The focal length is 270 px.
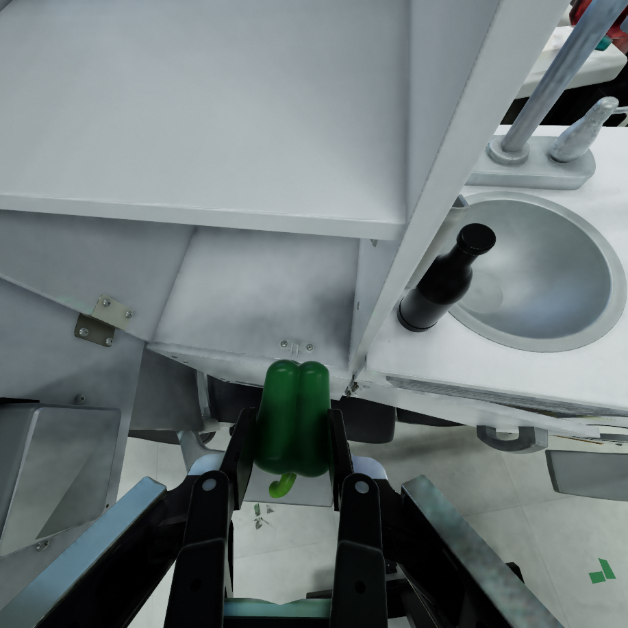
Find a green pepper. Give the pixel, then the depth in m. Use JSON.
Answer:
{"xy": [306, 399], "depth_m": 0.138}

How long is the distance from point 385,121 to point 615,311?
10.15 inches

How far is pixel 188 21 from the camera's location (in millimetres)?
132

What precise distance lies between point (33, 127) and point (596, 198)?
42.6 centimetres

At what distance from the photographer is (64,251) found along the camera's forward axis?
0.672 feet

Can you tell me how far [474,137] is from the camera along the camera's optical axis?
0.054 meters

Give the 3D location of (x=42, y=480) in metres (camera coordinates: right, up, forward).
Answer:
(-0.177, -0.107, 0.173)

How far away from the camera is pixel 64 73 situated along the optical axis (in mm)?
120

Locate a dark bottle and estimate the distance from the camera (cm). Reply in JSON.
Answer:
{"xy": [455, 266], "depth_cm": 15.1}

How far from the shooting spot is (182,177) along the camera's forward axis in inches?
3.68

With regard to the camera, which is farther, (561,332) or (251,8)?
(561,332)

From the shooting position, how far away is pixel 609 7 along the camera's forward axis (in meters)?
0.173

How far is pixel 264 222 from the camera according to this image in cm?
9.1

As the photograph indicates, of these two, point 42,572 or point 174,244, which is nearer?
point 42,572

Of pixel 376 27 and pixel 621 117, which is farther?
pixel 621 117

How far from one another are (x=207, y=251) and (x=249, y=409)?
0.975 feet

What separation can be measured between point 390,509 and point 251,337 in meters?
0.255

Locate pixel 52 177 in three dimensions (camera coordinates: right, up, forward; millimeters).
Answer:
(-99, 52, 96)

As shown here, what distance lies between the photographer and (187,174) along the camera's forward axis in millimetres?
94
